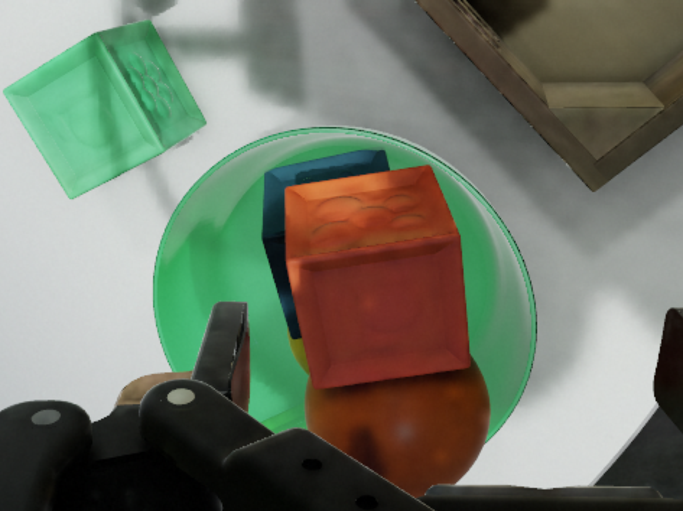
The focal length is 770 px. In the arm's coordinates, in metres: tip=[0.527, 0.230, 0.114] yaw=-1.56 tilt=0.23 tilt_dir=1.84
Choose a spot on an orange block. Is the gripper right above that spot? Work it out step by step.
Orange block: pixel (397, 230)
Spot straight below the gripper: (462, 182)
Error right in the picture ≈ -0.019 m
Error up in the picture ≈ -0.011 m
Picture right, in the arm's axes = (cos(yaw), sin(yaw)) = (cos(-1.56), sin(-1.56)) = (0.011, -1.000)
Picture up, in the arm's axes = (-sin(yaw), cos(yaw)) = (1.000, 0.011)
Move = error right · picture right + error up · picture up = -0.019 · (0.011, -1.000) + (-0.011) · (1.000, 0.011) = (-0.011, 0.019) m
Goal = tip + move = (0.527, 0.230) + (-0.011, 0.019) = (0.516, 0.249) m
Distance to move = √((-0.011)² + 0.019²) = 0.022 m
Lined up (within 0.02 m)? 0.022 ≥ 0.02, so no
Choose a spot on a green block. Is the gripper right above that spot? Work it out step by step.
Green block: pixel (104, 120)
Spot straight below the gripper: (462, 182)
Error right in the picture ≈ -0.150 m
Error up in the picture ≈ 0.004 m
Picture right, in the arm's axes = (cos(yaw), sin(yaw)) = (cos(-1.56), sin(-1.56)) = (0.011, -1.000)
Picture up, in the arm's axes = (-sin(yaw), cos(yaw)) = (1.000, 0.011)
Move = error right · picture right + error up · picture up = -0.150 · (0.011, -1.000) + 0.004 · (1.000, 0.011) = (0.002, 0.150) m
Goal = tip + move = (0.527, 0.230) + (0.002, 0.150) = (0.529, 0.380) m
Distance to move = √(0.002² + 0.150²) = 0.150 m
Lined up (within 0.02 m)? 0.150 ≥ 0.02, so no
